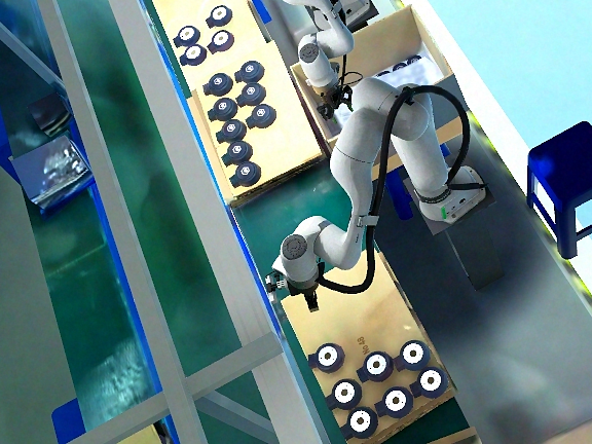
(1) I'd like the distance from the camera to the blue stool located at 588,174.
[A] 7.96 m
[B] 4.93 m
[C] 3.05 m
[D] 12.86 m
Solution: C
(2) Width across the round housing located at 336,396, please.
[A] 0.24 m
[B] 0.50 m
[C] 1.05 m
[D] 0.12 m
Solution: D
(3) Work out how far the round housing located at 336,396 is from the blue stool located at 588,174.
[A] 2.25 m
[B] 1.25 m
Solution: B
